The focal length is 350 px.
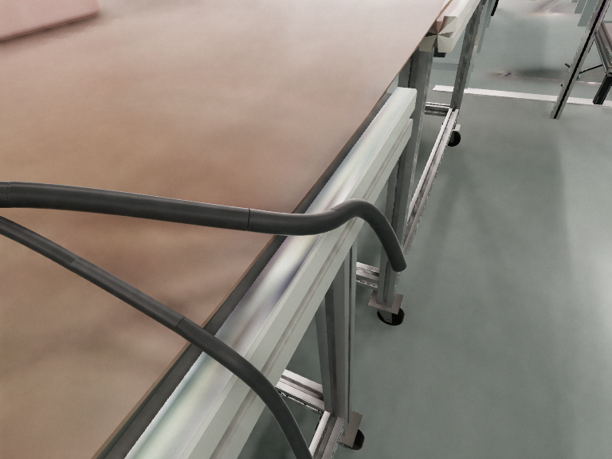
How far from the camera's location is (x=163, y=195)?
0.595 ft

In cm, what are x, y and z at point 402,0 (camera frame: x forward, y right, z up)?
(48.0, 13.2, 31.3)

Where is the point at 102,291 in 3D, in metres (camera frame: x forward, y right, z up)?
(0.137, -0.079, -0.024)

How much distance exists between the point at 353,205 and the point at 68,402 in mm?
122

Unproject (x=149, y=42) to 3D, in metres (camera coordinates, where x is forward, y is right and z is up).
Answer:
(0.415, -0.185, 0.221)

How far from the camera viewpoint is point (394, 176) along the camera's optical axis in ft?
2.070

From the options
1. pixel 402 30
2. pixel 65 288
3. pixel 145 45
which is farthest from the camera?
pixel 145 45

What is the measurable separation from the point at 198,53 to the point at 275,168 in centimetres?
24.8

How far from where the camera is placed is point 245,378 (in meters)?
0.105

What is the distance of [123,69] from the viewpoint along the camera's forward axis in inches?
13.58

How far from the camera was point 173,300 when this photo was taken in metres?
0.131

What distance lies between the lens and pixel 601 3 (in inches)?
54.46

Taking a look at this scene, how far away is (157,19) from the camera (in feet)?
1.675

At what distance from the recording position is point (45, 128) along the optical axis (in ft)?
0.837

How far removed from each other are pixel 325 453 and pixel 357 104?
1.871 ft

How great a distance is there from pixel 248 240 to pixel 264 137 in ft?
0.302

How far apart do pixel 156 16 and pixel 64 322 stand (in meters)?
0.552

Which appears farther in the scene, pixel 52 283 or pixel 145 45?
pixel 145 45

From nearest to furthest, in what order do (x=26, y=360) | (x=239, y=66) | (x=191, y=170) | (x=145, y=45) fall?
(x=26, y=360) < (x=191, y=170) < (x=239, y=66) < (x=145, y=45)

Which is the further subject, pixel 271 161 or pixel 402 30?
pixel 402 30

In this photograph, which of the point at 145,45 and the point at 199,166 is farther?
the point at 145,45

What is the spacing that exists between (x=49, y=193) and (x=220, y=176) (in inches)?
3.36

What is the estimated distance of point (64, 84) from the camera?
325mm
